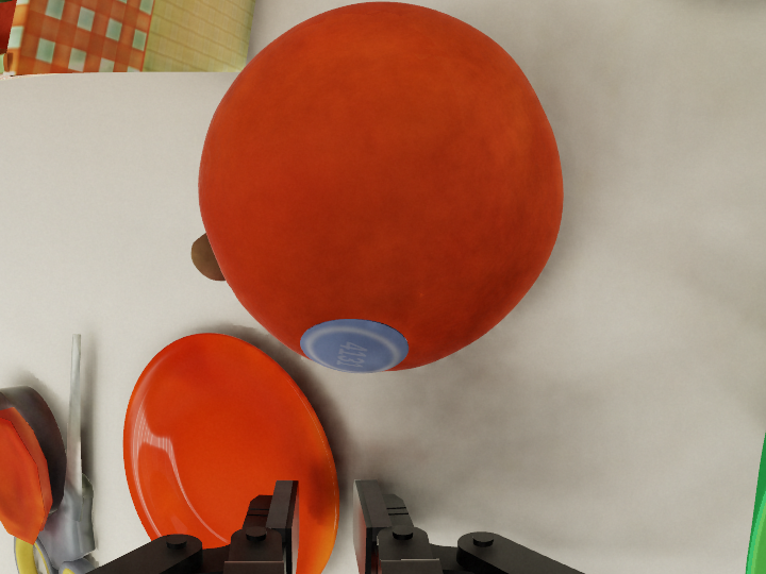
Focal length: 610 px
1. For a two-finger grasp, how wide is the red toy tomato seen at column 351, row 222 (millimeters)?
72 mm
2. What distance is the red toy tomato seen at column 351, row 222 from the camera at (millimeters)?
101 mm
